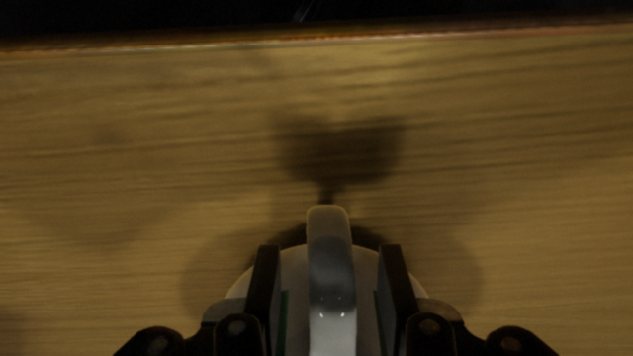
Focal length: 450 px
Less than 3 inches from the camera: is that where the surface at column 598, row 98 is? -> no
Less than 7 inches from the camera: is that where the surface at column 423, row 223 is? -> no
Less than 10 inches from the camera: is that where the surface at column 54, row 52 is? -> yes
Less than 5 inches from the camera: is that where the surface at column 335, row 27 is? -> no
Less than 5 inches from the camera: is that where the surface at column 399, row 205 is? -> no
